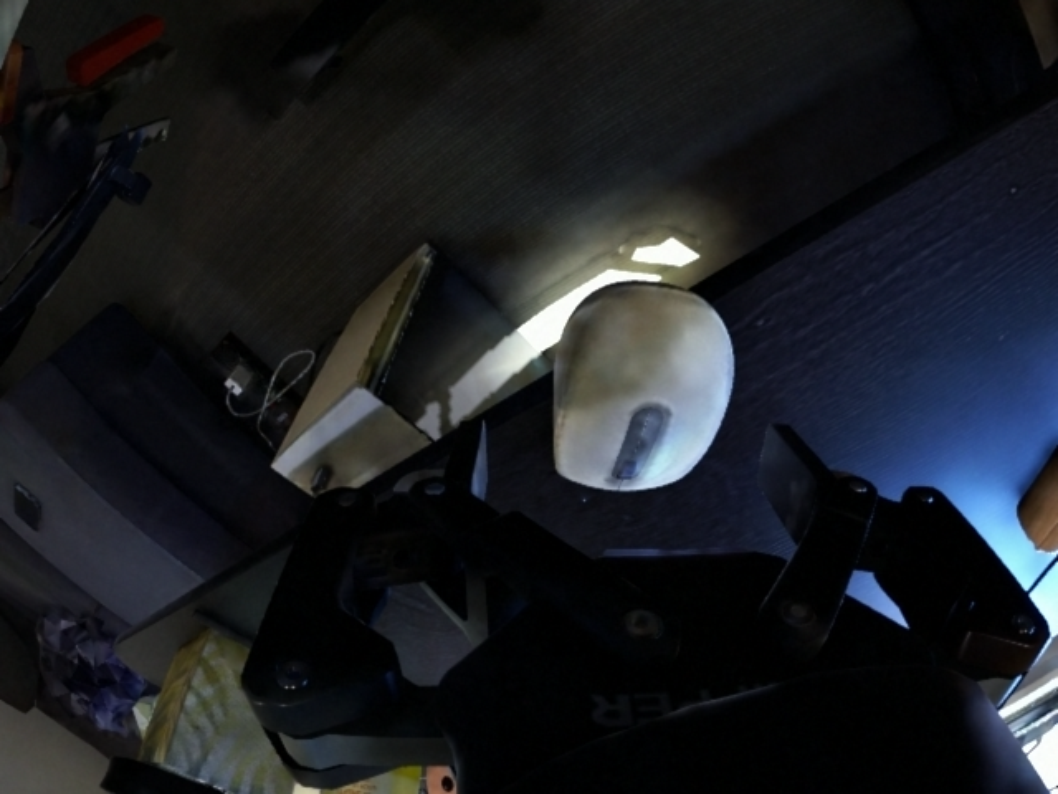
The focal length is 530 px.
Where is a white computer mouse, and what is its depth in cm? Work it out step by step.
Pixel: (668, 411)
Edge pixels: (554, 385), (732, 385)
Apparent span = 732 - 554 = 178 px
Real span ≈ 6.0 cm
Depth = focal length * real span / apparent span = 530 * 6.0 / 178 = 17.9 cm
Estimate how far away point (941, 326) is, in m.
0.180
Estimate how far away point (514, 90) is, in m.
0.752
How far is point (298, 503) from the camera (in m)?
1.221
